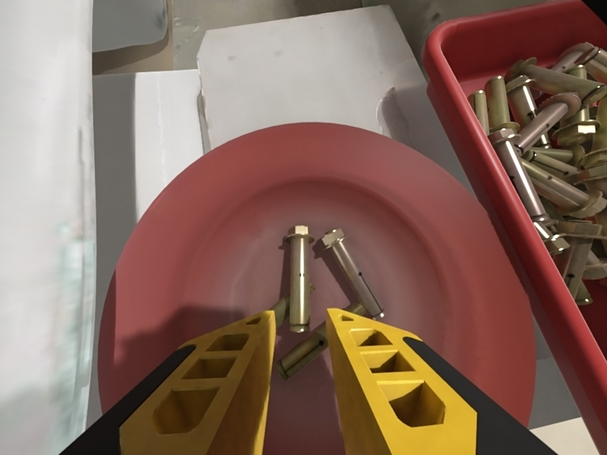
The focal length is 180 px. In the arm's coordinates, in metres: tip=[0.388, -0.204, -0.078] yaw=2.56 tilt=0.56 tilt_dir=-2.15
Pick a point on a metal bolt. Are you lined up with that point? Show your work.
Metal bolt: pixel (300, 252)
Spot straight below the gripper: (299, 314)
Gap right in the picture ≈ 0.002 m
Gap up in the picture ≈ 0.032 m
Picture right, in the arm's axes = (cos(yaw), sin(yaw)) = (cos(2.56), sin(2.56)) = (-0.836, 0.549)
Picture up, in the arm's axes = (-sin(yaw), cos(yaw)) = (-0.549, -0.836)
Move = gap right × picture right + gap up × picture up = 0.002 × (-0.836, 0.549) + 0.032 × (-0.549, -0.836) = (-0.019, -0.026) m
Goal = tip + move = (0.388, -0.204) + (-0.019, -0.026) = (0.369, -0.230) m
Length of the move = √((-0.019)² + (-0.026)²) = 0.032 m
Lined up (within 0.02 m)? 0.032 ≥ 0.02, so no
